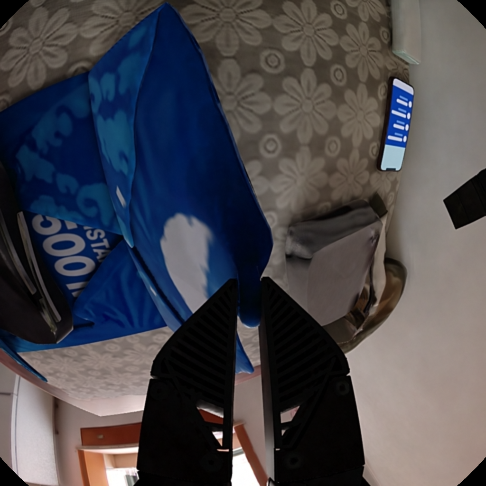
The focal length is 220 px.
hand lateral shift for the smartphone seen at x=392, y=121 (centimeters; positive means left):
-23.8
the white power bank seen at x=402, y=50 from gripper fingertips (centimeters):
39.9
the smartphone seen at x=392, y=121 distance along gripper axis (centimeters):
26.9
